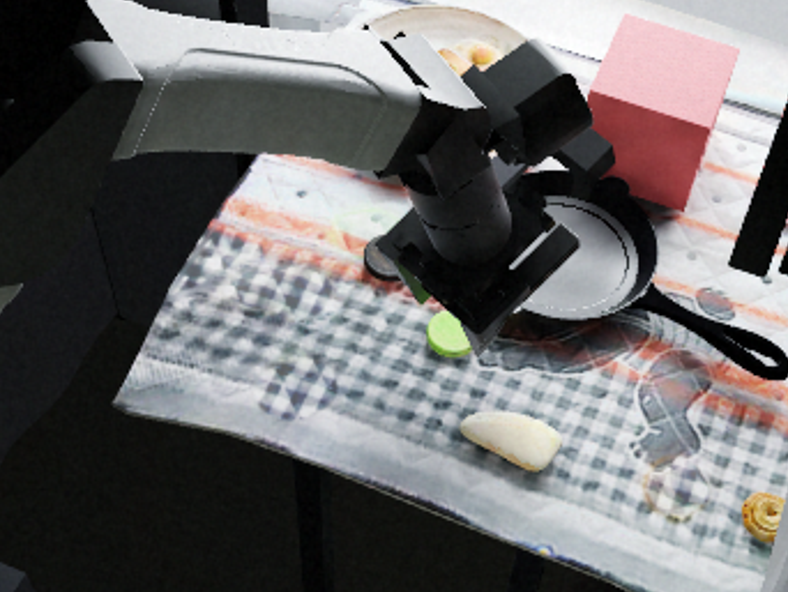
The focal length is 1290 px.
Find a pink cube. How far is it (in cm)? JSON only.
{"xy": [655, 97], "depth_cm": 100.8}
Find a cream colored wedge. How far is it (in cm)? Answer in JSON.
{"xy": [505, 431], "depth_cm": 92.7}
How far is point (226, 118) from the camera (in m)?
0.627
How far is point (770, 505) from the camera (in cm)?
91.7
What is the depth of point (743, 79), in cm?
120.2
